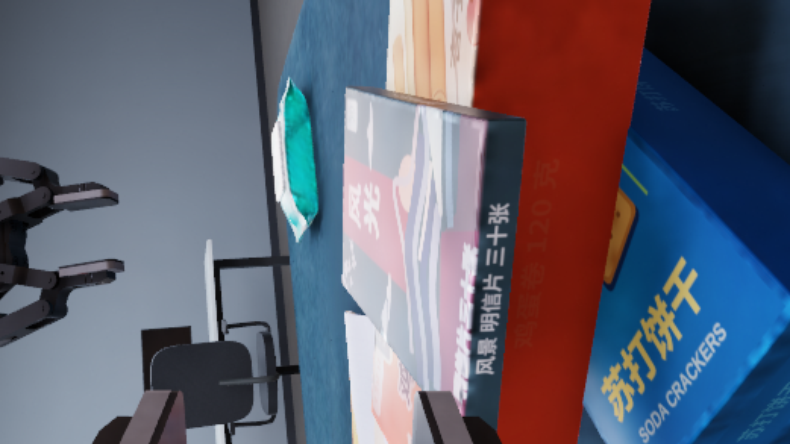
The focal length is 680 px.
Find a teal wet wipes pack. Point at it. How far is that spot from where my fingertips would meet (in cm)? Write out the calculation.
Where the fingertips would meet: at (298, 442), depth: about 13.6 cm
Teal wet wipes pack: at (297, 200), depth: about 91.9 cm
Forward = object depth - fingertip depth = 91.9 - 13.6 = 78.3 cm
Right of the fingertips: about -1.7 cm
Down from the fingertips: about -11.0 cm
Straight-line distance = sqrt(forward^2 + right^2 + down^2) = sqrt(78.3^2 + (-1.7)^2 + (-11.0)^2) = 79.1 cm
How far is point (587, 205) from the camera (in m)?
0.232
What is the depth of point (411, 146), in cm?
23.2
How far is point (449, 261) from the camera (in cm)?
20.6
